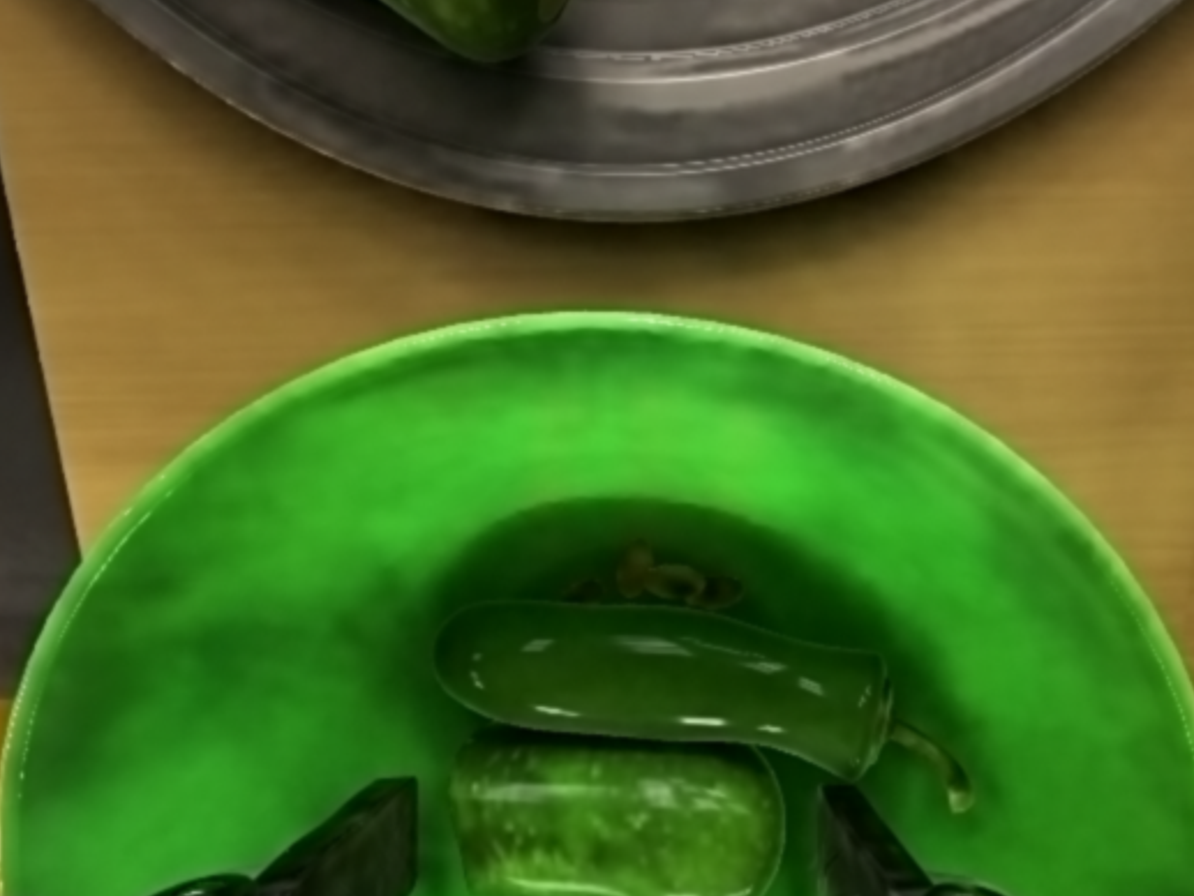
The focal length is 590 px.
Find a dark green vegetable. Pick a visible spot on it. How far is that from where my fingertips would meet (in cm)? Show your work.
Where the fingertips would meet: at (621, 810), depth ≈ 12.0 cm
Dark green vegetable: at (638, 647), depth ≈ 10.9 cm
Ahead = object depth − fingertip depth = 10.9 − 12.0 = -1.1 cm
Right of the fingertips ≈ 0.4 cm
Down from the fingertips ≈ -3.5 cm
Straight-line distance = √(ahead² + right² + down²) = √((-1.1)² + 0.4² + (-3.5)²) = 3.7 cm
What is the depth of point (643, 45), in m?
0.119
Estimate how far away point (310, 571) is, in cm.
9.7
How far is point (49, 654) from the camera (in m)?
0.070
